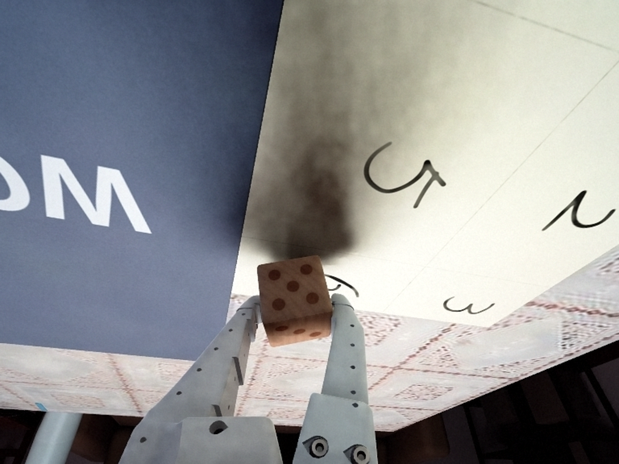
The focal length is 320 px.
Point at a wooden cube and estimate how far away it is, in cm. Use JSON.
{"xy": [304, 313], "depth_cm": 13.0}
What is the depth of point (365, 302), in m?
0.213
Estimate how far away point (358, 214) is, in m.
0.151
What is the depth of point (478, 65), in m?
0.101
